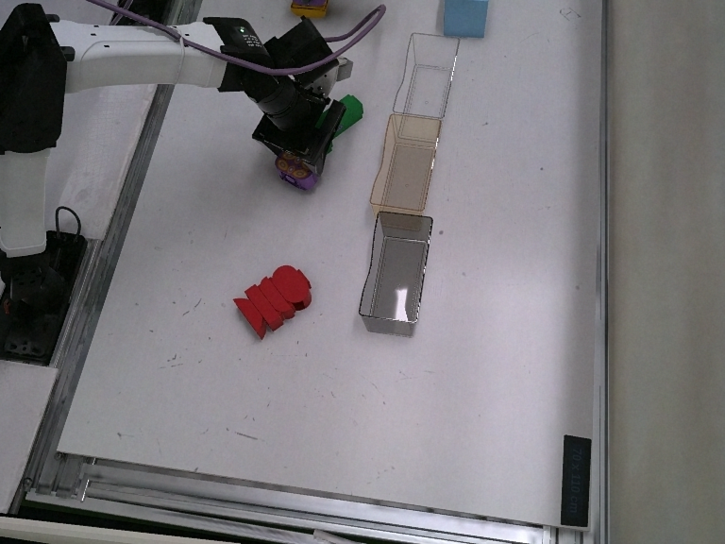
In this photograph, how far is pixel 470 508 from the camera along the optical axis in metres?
0.85

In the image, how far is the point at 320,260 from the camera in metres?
1.01

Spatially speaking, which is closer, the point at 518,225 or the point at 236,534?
the point at 236,534

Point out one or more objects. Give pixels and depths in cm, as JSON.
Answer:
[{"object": "colourless clear container", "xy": [421, 92], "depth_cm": 112.0}, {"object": "orange clear container", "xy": [413, 161], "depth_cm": 106.6}, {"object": "dark grey clear container", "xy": [407, 263], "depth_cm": 99.3}, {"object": "long red toy brick", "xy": [275, 315], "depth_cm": 94.4}]

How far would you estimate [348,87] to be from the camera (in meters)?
1.14

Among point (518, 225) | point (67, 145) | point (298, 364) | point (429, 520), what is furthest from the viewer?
point (67, 145)

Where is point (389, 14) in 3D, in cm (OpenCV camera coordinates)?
(4.8, -45.5, 120.1)

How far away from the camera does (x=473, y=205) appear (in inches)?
40.55

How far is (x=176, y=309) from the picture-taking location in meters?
0.99

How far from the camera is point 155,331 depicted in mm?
984

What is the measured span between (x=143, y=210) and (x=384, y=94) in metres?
0.43

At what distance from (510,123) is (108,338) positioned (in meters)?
0.70

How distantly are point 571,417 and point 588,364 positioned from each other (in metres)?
0.08

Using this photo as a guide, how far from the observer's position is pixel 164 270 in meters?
1.02

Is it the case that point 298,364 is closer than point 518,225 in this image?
Yes

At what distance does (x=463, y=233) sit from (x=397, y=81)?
0.30 meters

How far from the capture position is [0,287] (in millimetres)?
1028

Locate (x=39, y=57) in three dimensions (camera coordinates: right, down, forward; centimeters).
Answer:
(-30.9, -20.5, 64.9)
